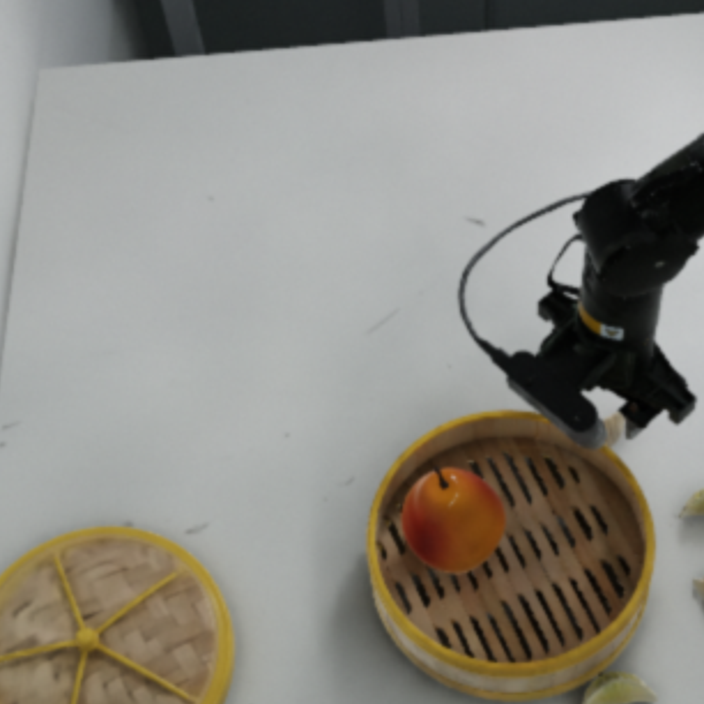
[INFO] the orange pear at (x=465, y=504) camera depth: 1.08m
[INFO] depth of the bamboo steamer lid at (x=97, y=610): 1.14m
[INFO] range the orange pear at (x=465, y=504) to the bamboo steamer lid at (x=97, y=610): 0.31m
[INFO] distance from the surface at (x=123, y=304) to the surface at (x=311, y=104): 0.28m
